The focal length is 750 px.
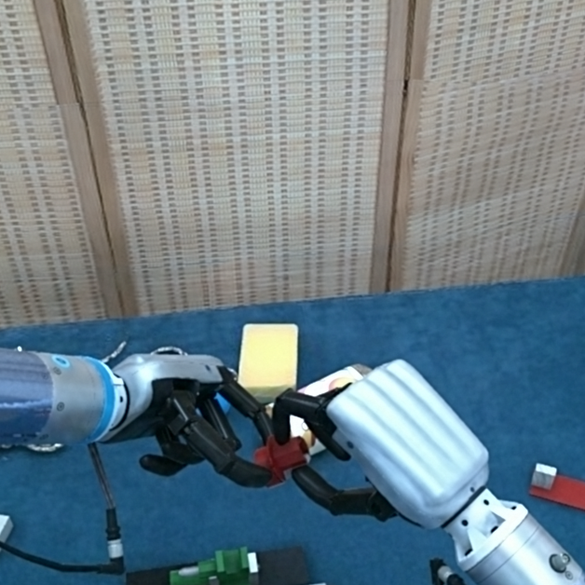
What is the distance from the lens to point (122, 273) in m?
1.31

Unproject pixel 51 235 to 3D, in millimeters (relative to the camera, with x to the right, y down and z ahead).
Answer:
(-405, -96, 1258)

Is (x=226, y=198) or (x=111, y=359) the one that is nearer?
(x=111, y=359)

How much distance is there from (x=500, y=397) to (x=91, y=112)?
71.8 centimetres

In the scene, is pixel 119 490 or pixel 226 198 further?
pixel 226 198

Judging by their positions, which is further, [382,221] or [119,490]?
[382,221]

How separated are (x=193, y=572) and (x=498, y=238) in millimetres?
1038

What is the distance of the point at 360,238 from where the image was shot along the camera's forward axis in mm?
1338

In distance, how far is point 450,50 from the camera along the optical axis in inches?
46.24

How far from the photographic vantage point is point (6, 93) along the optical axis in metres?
1.10

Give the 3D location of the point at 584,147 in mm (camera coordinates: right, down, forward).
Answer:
(566, -280, 1456)

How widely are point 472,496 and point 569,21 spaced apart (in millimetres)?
1034

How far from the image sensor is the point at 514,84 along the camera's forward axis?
1277 millimetres

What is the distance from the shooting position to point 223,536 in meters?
0.77

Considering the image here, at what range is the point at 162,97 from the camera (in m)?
1.13

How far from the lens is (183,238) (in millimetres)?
1292

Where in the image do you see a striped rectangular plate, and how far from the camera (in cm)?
[576, 489], 80.6 cm

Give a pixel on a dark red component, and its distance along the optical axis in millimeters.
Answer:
[273,455], 546 millimeters

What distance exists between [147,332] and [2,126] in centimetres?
40.9
